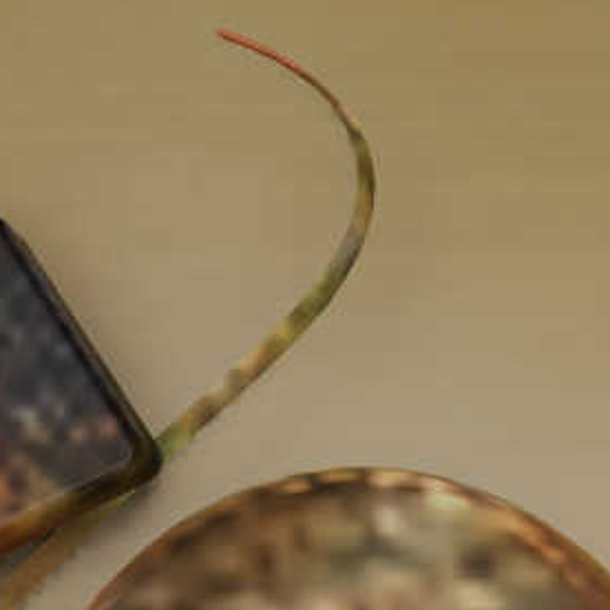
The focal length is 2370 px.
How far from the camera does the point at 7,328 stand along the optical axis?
0.442 m

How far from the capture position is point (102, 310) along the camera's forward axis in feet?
1.529

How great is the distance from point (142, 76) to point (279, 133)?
3.4 centimetres

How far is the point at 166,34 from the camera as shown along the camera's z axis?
20.50 inches

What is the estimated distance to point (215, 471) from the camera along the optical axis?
0.441m

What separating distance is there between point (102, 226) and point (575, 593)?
181 millimetres

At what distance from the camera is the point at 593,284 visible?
18.86 inches

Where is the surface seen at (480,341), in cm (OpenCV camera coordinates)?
(3.4, 0.7, 46.7)

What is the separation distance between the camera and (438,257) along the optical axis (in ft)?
1.579

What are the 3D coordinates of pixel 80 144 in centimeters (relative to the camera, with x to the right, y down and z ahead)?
(-4.7, -3.3, 49.6)

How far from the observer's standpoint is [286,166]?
0.496 meters

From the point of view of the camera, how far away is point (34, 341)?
1.447 feet

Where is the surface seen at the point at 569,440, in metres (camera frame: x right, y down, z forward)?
(0.050, 0.026, 0.451)

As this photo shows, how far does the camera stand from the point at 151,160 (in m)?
0.495
